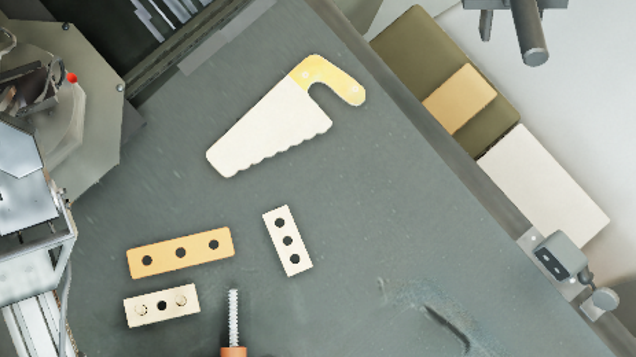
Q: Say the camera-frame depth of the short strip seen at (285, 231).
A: Roughly 1.37 metres.
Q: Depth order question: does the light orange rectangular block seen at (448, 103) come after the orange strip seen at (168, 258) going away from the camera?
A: yep
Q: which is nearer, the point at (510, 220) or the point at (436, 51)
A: It's the point at (510, 220).
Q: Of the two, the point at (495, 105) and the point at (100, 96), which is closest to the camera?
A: The point at (100, 96) sits closer.
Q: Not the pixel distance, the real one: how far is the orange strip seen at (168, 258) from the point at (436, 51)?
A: Straight line: 0.46 metres.
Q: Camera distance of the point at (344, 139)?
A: I'd say 1.39 metres.
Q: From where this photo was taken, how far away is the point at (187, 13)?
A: Its depth is about 1.41 metres.
